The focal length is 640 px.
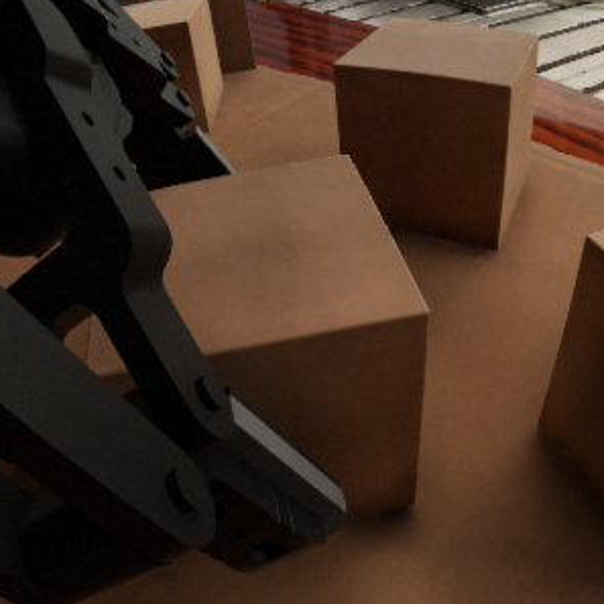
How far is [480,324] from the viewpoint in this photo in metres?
0.188

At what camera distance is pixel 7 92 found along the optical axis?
0.075 m

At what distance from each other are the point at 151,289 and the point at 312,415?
1.85 inches

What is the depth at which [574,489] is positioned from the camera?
142 millimetres

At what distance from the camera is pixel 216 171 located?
0.162 meters

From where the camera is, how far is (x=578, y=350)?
0.131 metres

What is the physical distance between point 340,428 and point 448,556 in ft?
0.143

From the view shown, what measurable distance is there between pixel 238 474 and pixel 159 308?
0.085 ft

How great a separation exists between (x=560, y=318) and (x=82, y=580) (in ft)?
0.545

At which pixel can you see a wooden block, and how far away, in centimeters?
(417, 141), 20.2 centimeters

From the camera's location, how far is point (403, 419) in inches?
4.80

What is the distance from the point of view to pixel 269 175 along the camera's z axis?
0.144 metres

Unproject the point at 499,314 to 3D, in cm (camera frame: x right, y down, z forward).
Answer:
(6.1, 0.3, 19.1)

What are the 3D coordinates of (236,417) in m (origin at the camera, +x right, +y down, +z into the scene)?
(-0.009, 0.016, 0.086)

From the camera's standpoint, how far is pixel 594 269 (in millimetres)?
119

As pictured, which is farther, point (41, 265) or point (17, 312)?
point (41, 265)
